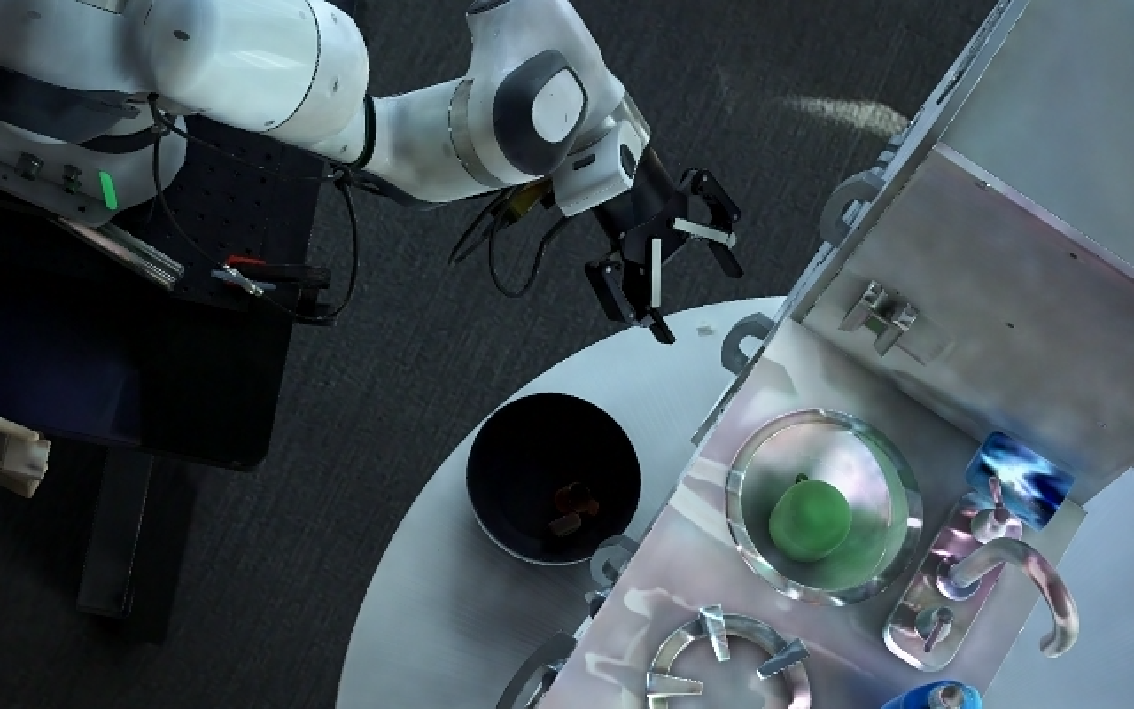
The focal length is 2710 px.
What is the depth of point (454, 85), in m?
2.194
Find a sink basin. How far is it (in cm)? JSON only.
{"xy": [787, 444], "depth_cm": 227.1}
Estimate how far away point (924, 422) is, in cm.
226.9
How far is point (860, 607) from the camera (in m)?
2.207
